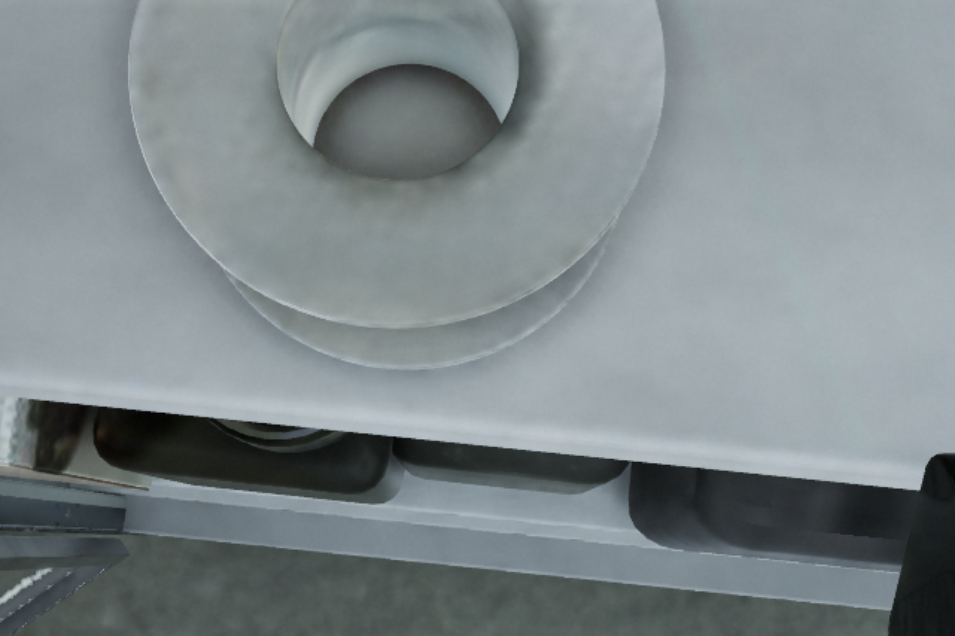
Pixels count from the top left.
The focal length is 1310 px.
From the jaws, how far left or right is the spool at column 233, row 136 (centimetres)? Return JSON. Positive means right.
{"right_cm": -1.9}
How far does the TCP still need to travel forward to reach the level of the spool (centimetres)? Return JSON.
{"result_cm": 2.7}
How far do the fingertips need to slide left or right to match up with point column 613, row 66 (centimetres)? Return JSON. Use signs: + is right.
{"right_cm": 1.7}
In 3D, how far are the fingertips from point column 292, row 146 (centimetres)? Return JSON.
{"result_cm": 3.5}
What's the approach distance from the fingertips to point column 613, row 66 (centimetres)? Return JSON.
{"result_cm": 3.2}
